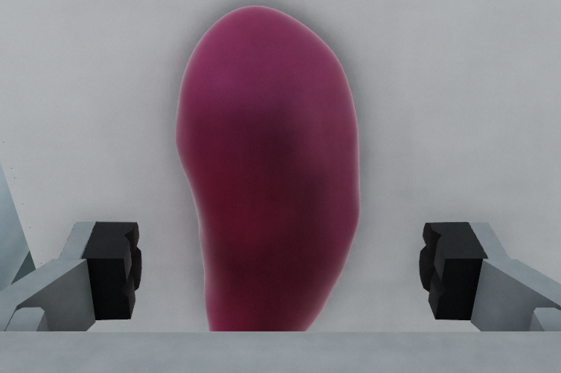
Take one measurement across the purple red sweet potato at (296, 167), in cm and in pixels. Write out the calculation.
Real span ≈ 4.3 cm
Edge pixels: (183, 171), (359, 166)
Apparent span = √((359 - 183)² + (171 - 166)²) = 176 px
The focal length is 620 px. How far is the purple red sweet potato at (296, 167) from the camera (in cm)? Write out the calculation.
Depth = focal length · real span / apparent span = 620 · 4.3 / 176 = 15.1 cm
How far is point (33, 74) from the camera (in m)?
0.17
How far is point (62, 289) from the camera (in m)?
0.13
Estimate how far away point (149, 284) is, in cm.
20.5
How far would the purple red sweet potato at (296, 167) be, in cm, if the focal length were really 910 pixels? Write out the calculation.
Depth = focal length · real span / apparent span = 910 · 4.3 / 176 = 22.2 cm
